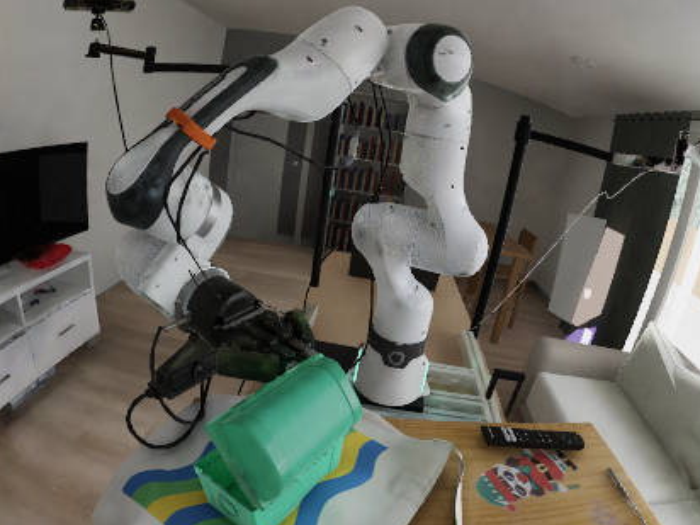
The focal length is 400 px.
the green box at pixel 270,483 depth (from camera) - 0.247 m
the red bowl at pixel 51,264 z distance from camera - 1.625 m
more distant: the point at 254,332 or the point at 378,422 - the point at 378,422
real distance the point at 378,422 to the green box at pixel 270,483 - 0.244 m
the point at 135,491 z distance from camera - 0.301 m
